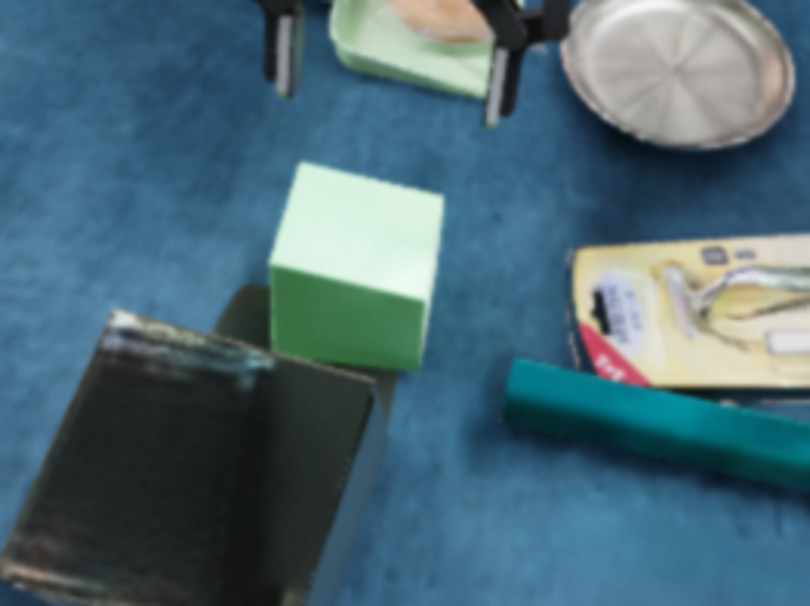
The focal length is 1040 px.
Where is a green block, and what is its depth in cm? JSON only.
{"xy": [321, 263], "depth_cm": 44.5}
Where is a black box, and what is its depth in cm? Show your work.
Location: (260, 484)
Edge pixels: (64, 414), (362, 513)
Apparent span = sqrt((362 - 64)**2 + (513 - 414)**2) = 314 px
Physical span ~ 12.0 cm
Distance from the camera = focal length * physical span / apparent span = 1040 * 12.0 / 314 = 39.7 cm
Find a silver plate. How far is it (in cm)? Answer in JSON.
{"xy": [669, 72], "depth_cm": 62.7}
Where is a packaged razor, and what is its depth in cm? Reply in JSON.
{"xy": [749, 321], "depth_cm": 52.7}
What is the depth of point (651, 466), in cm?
48.9
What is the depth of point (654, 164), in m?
0.589
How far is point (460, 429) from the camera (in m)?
0.490
